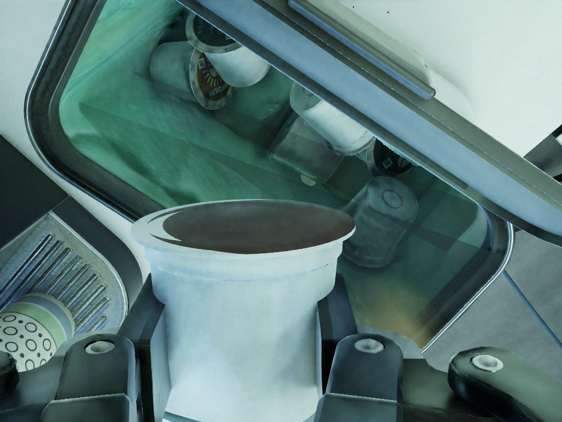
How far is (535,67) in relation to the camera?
0.469 metres

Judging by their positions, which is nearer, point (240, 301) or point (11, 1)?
point (240, 301)

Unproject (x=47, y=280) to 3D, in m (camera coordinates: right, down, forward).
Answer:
(-0.213, 0.063, 0.578)

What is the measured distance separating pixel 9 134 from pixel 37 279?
133mm

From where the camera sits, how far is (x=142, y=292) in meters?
0.142

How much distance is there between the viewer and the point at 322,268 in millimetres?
136

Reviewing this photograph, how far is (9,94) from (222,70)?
0.251m

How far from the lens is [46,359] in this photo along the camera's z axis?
0.536 metres

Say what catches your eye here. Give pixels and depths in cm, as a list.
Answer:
- white coffee pod [234,350]: 13.2 cm
- drip tray [100,238]: 57.2 cm

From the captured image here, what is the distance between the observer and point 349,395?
91mm

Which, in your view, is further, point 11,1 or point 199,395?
point 11,1

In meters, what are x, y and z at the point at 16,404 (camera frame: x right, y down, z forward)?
(-0.044, 0.032, 0.105)

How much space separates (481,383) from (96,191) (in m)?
0.270

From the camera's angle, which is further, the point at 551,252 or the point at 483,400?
the point at 551,252

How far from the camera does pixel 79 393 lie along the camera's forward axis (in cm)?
9.8

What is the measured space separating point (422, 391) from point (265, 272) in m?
0.037

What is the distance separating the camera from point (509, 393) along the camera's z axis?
3.84 inches

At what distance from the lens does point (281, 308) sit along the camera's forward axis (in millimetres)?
131
